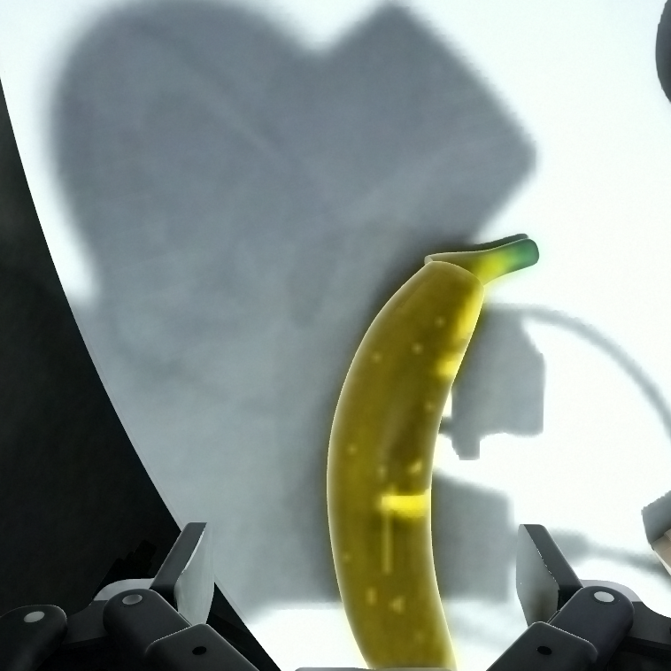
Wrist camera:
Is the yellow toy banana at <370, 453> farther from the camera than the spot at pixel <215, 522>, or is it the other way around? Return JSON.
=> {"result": "spot at pixel <215, 522>"}
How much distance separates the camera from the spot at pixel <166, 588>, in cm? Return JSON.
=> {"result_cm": 14.7}
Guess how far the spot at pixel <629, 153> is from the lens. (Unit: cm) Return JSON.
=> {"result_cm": 22.3}
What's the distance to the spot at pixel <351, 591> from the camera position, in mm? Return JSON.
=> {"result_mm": 217}
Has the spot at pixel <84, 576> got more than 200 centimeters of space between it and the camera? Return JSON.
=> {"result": false}
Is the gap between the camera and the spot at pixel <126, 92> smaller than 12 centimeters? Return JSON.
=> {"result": false}
